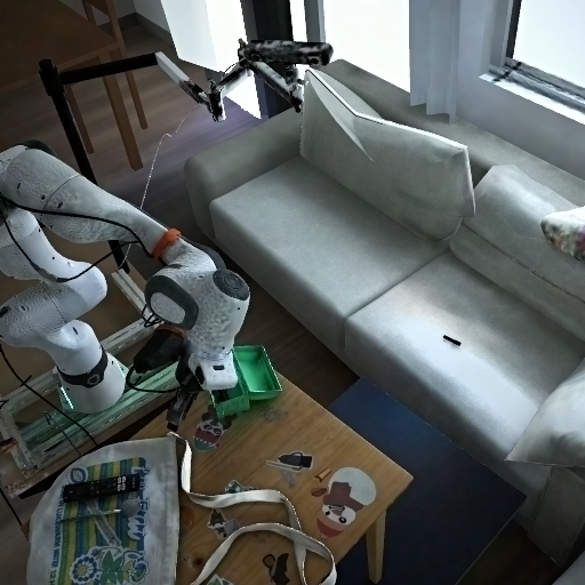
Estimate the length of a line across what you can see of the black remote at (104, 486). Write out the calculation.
Real size: about 15.6 cm
Opposite edges: (62, 494), (140, 481)
Apparent size = sqrt((140 - 62)^2 + (494 - 481)^2) = 79 px
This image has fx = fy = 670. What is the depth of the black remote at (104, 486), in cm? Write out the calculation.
Distance = focal length * real size / apparent size = 670 * 15.6 / 79 = 132.3 cm
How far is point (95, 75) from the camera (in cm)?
163.9
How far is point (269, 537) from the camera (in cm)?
125.1
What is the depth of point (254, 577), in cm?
120.2
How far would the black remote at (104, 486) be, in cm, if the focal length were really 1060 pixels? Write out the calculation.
Distance = focal length * real size / apparent size = 1060 * 15.6 / 79 = 209.3 cm
